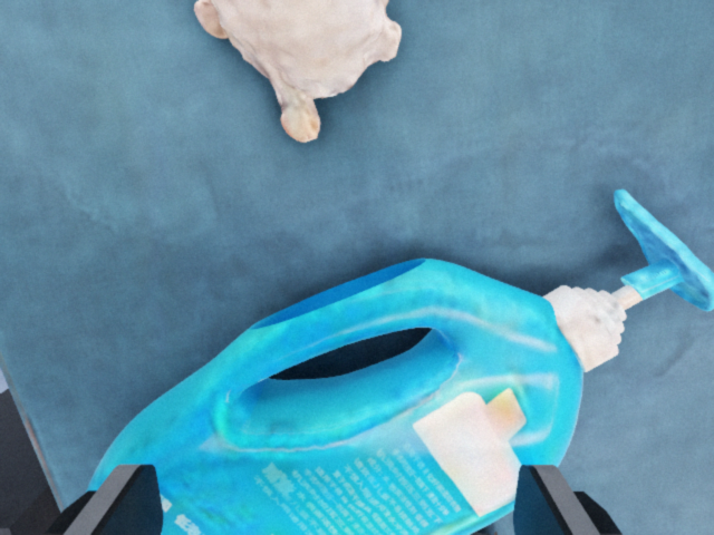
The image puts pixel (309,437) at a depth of 16 centimeters.
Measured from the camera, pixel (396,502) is 17 centimeters away.
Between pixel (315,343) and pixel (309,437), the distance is 4 centimeters.
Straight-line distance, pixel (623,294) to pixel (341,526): 15 centimeters.
